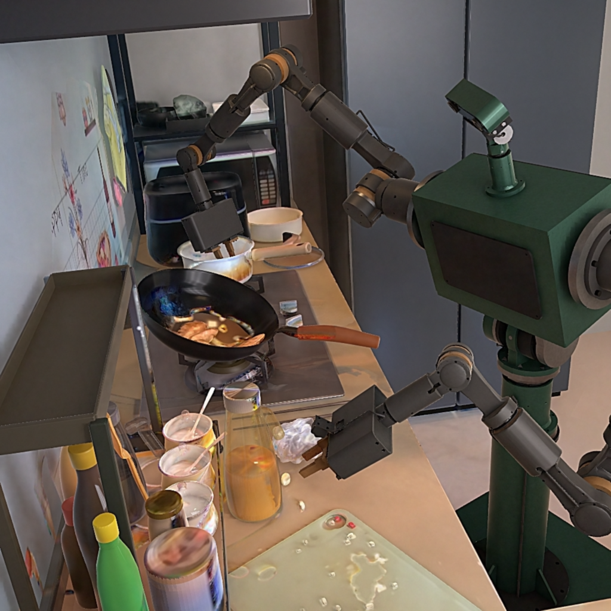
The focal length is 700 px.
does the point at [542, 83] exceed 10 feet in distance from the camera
nope
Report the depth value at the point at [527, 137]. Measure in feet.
7.6
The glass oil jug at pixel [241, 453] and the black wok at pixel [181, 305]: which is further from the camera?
black wok
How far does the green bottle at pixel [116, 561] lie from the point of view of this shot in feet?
2.3
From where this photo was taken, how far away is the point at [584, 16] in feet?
7.2
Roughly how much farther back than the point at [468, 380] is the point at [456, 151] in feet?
4.2
